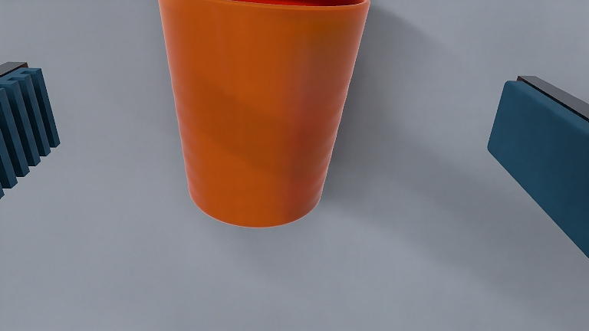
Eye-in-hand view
**Question:** Which is farther from the spot the photo was taken from, the point at [451, 260] or the point at [554, 148]?
A) the point at [554, 148]
B) the point at [451, 260]
**Answer:** B

**Question:** How far does the point at [360, 109] lie from the point of view of this shot?
A) 190 millimeters
B) 339 millimeters
**Answer:** A

**Question:** How far into the scene is the point at [563, 4], counting from the camera?
A) 44 millimeters
B) 175 millimeters
C) 87 millimeters
**Answer:** B

**Question:** How far does the camera sit from the point at [318, 40]?
A) 49 millimeters
B) 118 millimeters
C) 76 millimeters
**Answer:** B

**Question:** camera to the point at [148, 289] distance pls
A) 226 millimeters
B) 125 millimeters
**Answer:** A

**Question:** If you measured straight from the point at [360, 109] to the point at [188, 11] with a ruler, what would you get?
A) 65 millimeters
B) 143 millimeters
C) 96 millimeters
**Answer:** C

**Question:** depth of the point at [188, 11]
A) 115 millimeters
B) 54 millimeters
**Answer:** A

